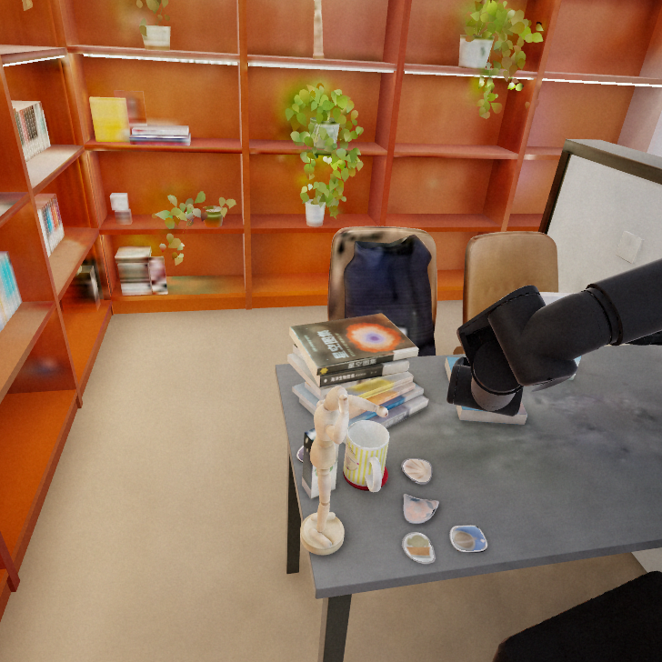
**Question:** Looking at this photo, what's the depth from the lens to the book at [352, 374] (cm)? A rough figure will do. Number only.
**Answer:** 104

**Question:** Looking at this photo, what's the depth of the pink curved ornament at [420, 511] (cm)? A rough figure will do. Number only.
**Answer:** 90

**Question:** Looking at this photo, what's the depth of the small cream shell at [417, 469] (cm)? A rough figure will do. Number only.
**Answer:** 99

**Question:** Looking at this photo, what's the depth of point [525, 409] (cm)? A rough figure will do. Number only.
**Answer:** 113

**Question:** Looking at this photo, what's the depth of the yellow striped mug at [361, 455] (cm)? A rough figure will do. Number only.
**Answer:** 91

